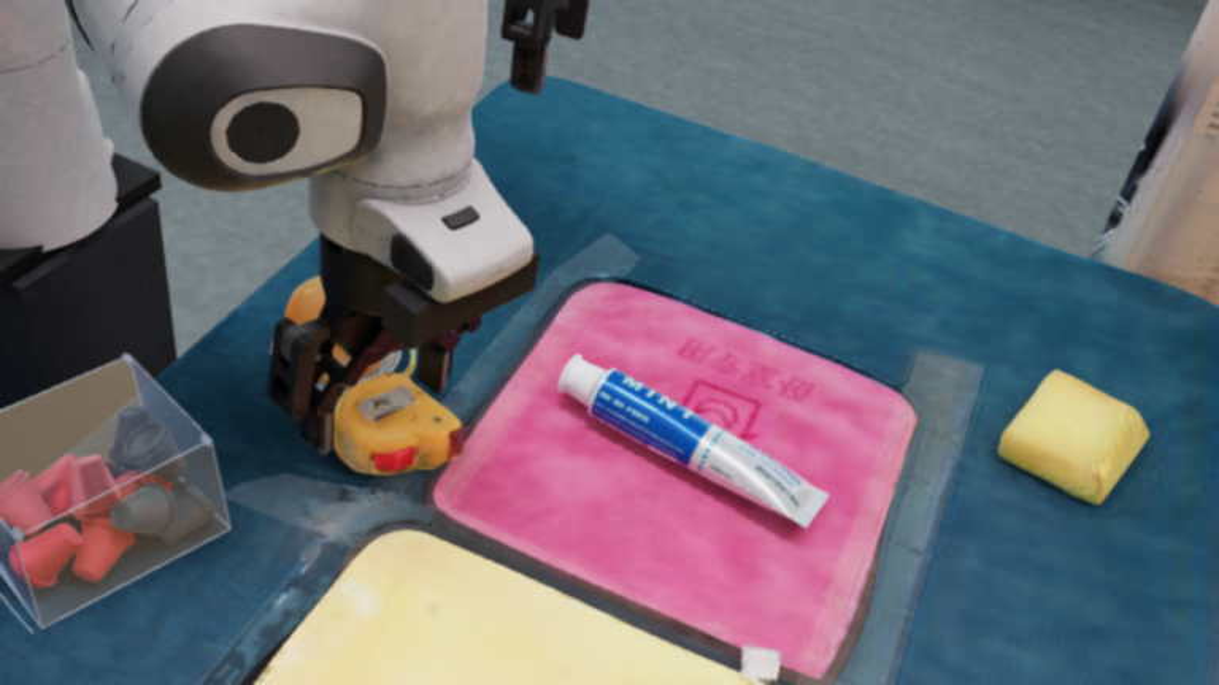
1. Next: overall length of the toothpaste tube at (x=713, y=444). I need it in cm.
Approximately 17.2 cm.
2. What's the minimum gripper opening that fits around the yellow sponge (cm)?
Approximately 8.9 cm.
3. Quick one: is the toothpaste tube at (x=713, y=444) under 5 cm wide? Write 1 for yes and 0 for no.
1
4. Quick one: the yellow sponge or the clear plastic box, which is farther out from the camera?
The yellow sponge.
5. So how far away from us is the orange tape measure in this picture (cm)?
Approximately 76.5 cm.
